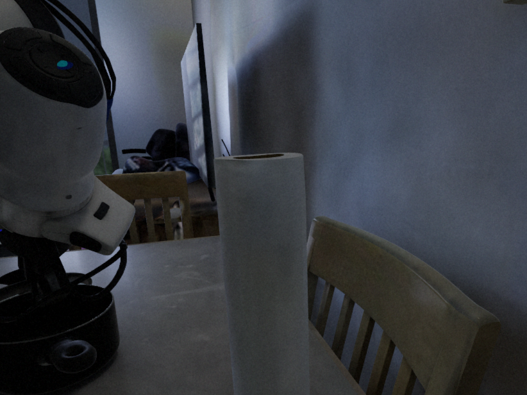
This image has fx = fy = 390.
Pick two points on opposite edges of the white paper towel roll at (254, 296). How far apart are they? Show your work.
Physical size: about 7.9 cm
Endpoints: (225, 299), (307, 293)
Size in the image = sqrt((307 - 225)^2 + (299 - 293)^2) = 82 px
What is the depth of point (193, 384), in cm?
48.4
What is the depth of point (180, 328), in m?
0.615
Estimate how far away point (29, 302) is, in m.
0.566
